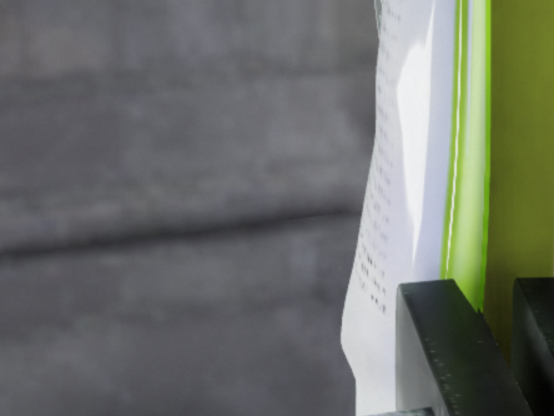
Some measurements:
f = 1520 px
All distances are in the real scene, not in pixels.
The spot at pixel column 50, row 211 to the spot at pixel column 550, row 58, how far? Approximately 336 millimeters
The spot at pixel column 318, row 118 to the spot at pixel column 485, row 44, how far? Approximately 364 millimeters
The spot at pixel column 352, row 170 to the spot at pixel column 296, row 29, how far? Approximately 51 millimeters
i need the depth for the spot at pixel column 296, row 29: Approximately 510 millimeters
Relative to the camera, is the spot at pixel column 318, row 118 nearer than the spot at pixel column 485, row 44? No
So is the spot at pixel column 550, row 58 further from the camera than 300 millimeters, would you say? No
